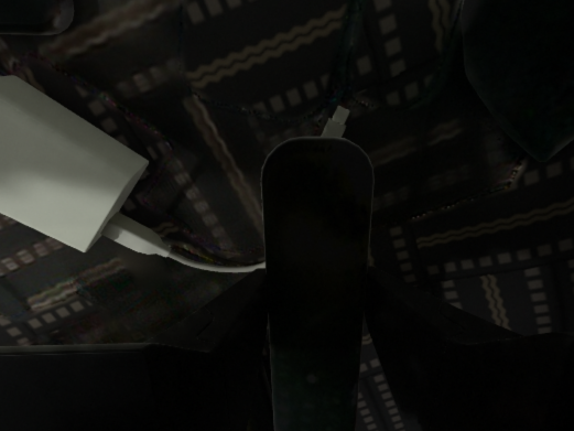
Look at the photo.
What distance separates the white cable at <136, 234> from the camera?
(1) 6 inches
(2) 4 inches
(1) 6 inches
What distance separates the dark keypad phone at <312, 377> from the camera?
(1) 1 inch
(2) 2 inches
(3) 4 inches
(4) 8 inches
(3) 4 inches
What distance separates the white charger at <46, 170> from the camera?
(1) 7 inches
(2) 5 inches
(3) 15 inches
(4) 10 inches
(2) 5 inches
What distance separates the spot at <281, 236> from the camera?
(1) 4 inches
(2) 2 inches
(1) 4 inches
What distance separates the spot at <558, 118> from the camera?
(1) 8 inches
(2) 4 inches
(2) 4 inches
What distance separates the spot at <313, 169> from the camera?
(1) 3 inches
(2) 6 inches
(1) 3 inches
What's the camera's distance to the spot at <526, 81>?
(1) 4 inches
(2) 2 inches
(1) 4 inches
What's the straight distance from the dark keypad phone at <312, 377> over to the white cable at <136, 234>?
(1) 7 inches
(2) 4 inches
(2) 4 inches
